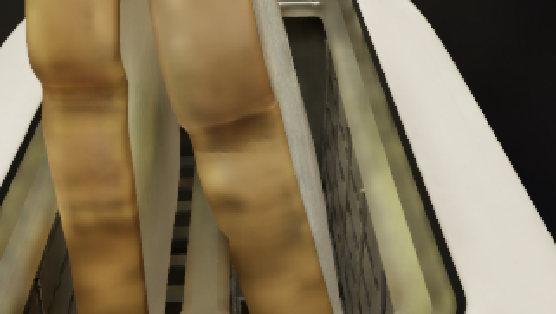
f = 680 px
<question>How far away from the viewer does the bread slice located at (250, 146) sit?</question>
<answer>0.120 m</answer>
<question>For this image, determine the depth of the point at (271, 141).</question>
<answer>0.120 m</answer>
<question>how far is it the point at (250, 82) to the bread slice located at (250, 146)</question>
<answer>0.014 m</answer>
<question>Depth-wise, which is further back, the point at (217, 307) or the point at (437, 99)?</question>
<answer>The point at (437, 99)</answer>
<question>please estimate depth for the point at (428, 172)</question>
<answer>0.139 m</answer>
